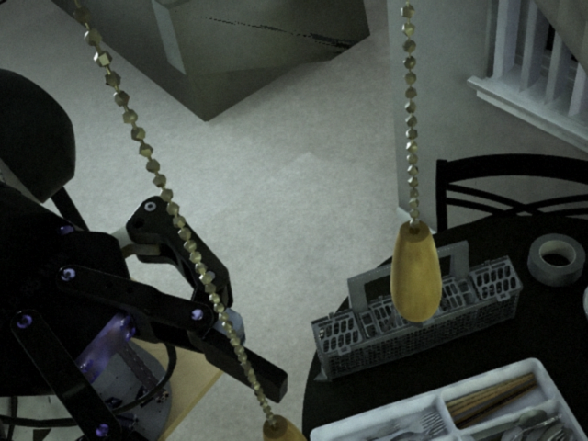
lens-to-grey tape roll at (570, 273) distance = 1.47 m
the white cutlery tray at (418, 403) or point (58, 121) farther away = the white cutlery tray at (418, 403)
the chair at (519, 163) camera distance = 1.64 m
the grey spoon at (535, 418) depth value = 1.29 m
far object the grey dishwasher cutlery basket at (462, 277) vs point (151, 295) = the grey dishwasher cutlery basket at (462, 277)
shallower of point (145, 384) and point (530, 238) = point (145, 384)
the fork at (418, 429) z distance from camera = 1.33 m
